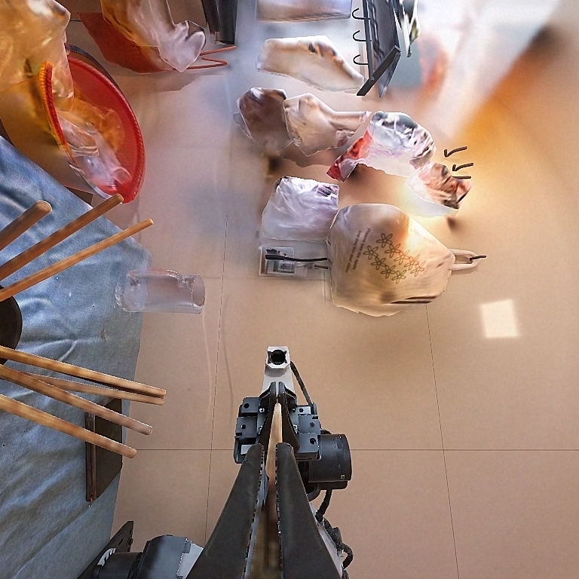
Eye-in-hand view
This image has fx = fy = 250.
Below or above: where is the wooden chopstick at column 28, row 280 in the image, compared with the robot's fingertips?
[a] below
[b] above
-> b
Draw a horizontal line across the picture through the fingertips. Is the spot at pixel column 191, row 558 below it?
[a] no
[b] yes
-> b
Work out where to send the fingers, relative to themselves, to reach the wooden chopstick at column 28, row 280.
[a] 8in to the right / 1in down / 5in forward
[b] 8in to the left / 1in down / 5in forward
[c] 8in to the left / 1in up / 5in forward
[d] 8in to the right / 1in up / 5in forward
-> c
